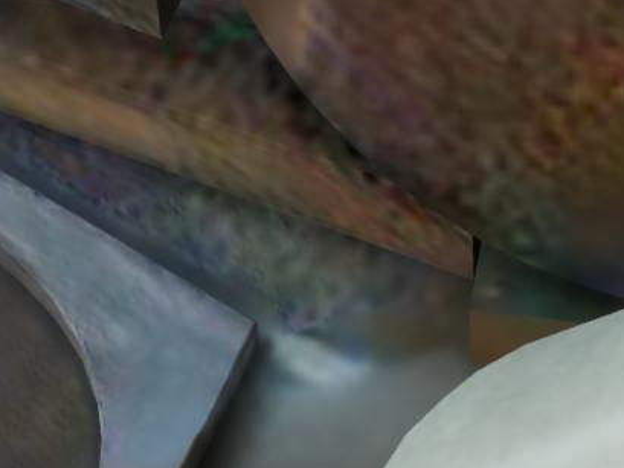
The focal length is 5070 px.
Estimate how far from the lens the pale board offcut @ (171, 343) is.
I'd say 4.3 feet.
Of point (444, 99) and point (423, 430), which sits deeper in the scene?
Point (444, 99) is further away.
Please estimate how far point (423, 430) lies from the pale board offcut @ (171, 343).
Estimated: 1.4 feet.
